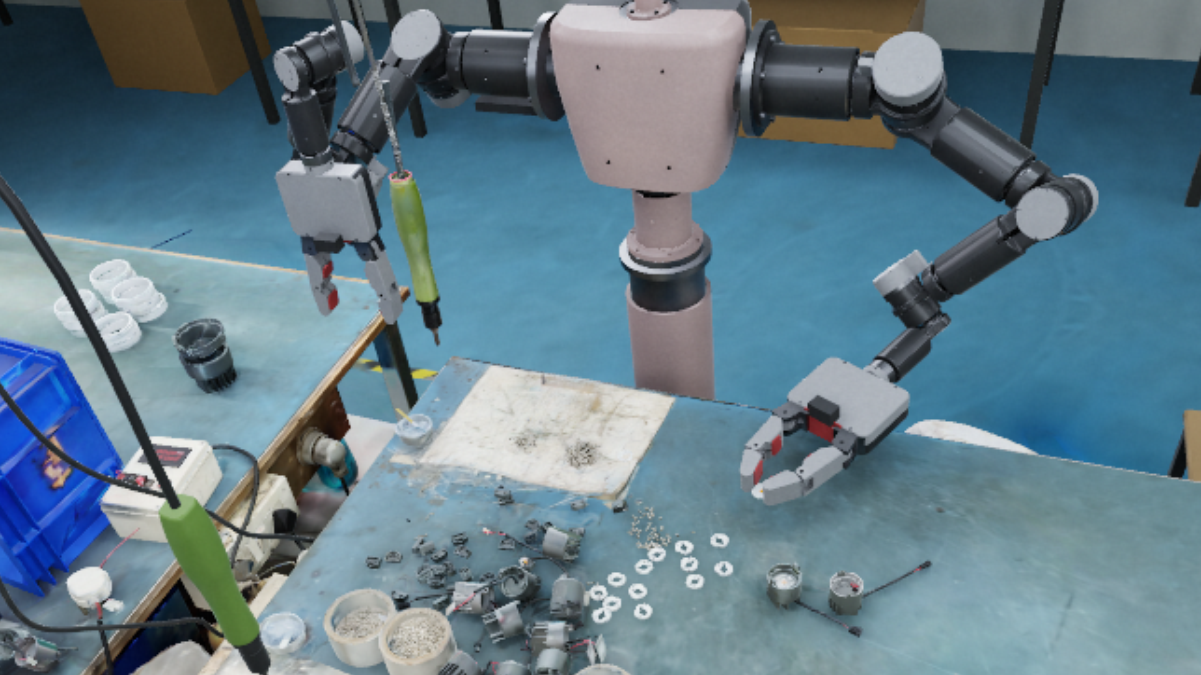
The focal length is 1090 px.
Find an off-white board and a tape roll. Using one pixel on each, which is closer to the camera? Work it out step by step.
Off-white board: pixel (482, 450), depth ≈ 176.0 cm
Tape roll: pixel (398, 668), depth ≈ 142.6 cm
Compare the depths: 142.6 < 176.0
Closer: tape roll
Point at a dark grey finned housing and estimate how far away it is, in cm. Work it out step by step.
Location: (207, 336)
Edge pixels: (194, 320), (214, 391)
Size in pixels = √((214 − 194)² + (391 − 320)²) = 74 px
Actual size ≈ 13.0 cm
Distance from the camera = focal length × actual size ÷ size in pixels = 1090 × 13.0 ÷ 74 = 191.5 cm
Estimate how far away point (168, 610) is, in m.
1.850
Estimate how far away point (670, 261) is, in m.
1.889
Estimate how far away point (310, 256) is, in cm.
178.1
